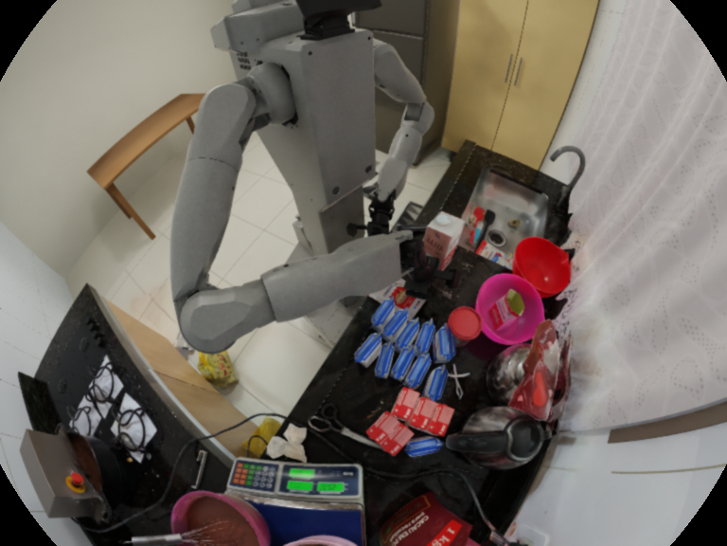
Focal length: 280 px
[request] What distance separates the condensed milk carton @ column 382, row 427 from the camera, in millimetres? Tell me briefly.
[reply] Roughly 531 mm.
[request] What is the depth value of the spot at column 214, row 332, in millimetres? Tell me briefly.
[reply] Around 413 mm.
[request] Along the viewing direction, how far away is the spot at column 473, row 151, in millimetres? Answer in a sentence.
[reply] It's about 1176 mm away.
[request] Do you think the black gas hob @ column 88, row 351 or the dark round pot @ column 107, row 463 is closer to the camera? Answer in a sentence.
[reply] It's the dark round pot.
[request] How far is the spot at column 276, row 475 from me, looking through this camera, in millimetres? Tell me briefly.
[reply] Estimated at 522 mm.
